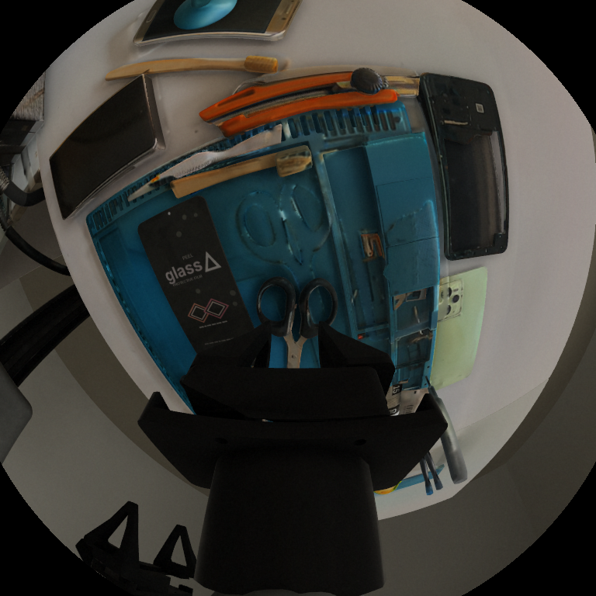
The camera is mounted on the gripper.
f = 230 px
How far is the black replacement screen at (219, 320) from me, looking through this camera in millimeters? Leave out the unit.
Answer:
201
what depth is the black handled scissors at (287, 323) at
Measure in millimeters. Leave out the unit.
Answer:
195
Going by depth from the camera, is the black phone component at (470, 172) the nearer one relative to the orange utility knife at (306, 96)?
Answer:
no
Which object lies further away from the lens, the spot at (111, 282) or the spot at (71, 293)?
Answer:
spot at (71, 293)
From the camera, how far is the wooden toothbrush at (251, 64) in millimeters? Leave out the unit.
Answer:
100
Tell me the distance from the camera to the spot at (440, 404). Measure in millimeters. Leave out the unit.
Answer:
183
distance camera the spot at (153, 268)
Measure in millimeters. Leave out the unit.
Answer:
178
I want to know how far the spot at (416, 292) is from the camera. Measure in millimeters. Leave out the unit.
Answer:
185
